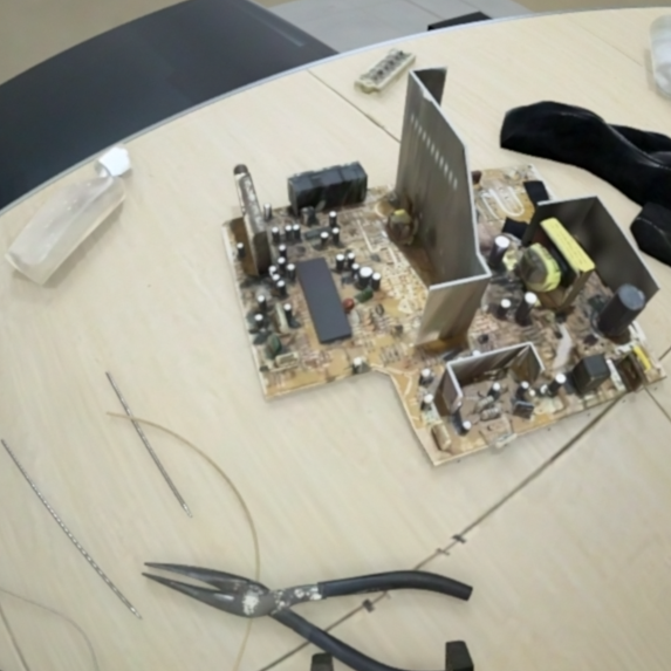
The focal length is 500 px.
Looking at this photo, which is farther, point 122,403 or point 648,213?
point 648,213

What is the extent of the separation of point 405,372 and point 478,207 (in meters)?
0.150

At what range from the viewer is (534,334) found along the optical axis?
30.2 cm

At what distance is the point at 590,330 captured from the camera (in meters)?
0.303

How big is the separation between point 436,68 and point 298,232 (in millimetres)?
141

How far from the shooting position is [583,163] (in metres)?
0.387

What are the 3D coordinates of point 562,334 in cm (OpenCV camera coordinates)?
(14.6, -0.3, 30.2)

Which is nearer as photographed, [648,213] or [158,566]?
[158,566]

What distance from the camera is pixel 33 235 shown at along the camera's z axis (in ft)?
1.094

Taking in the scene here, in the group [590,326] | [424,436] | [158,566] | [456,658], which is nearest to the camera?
[456,658]

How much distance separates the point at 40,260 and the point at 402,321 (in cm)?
26.1

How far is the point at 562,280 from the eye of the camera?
295 millimetres

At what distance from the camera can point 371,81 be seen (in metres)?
0.435

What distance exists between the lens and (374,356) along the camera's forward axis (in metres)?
0.294

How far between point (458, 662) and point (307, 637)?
0.299 feet

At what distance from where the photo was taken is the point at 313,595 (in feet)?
0.736

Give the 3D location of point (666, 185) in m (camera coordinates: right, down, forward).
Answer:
(0.282, -0.137, 0.356)
